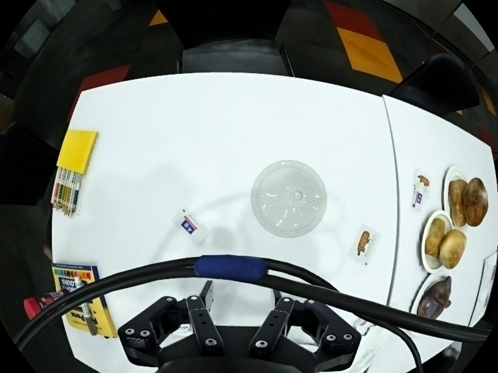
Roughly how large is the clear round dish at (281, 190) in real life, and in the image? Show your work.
Actual size ≈ 12.0 cm
Opposite edges: (288, 160), (288, 238)
Apparent size = 238 − 160 = 78 px
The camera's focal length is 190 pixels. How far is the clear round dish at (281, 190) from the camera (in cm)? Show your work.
Distance from the camera = focal length × actual size ÷ apparent size = 190 × 12.0 ÷ 78 = 29.2 cm
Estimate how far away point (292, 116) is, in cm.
32.6
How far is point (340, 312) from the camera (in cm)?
27.4
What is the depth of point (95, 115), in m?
0.327
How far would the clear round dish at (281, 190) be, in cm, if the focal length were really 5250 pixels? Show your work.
Distance from the camera = focal length × actual size ÷ apparent size = 5250 × 12.0 ÷ 78 = 807.7 cm
